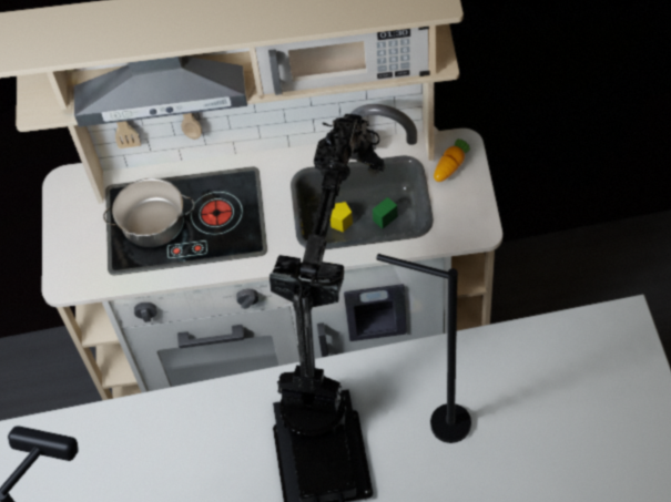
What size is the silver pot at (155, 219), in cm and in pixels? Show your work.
Physical size ≈ 12.4 cm
Edge pixels: (128, 239), (171, 183)
Apparent size = √((171 − 128)² + (239 − 183)²) = 71 px
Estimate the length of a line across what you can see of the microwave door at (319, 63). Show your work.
Physical size ≈ 27.1 cm
Edge pixels: (259, 71), (428, 51)
Apparent size = √((428 − 259)² + (71 − 51)²) = 170 px
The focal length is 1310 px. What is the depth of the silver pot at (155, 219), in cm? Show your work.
Depth = focal length × physical size / apparent size = 1310 × 12.4 / 71 = 228.8 cm
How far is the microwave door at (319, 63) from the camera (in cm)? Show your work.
Depth = focal length × physical size / apparent size = 1310 × 27.1 / 170 = 208.8 cm
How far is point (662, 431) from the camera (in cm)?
223.3
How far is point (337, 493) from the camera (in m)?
2.146
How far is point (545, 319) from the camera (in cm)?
235.1
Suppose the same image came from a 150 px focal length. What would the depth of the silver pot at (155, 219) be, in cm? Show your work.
Depth = focal length × physical size / apparent size = 150 × 12.4 / 71 = 26.2 cm
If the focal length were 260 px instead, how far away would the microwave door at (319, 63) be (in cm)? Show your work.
Depth = focal length × physical size / apparent size = 260 × 27.1 / 170 = 41.4 cm
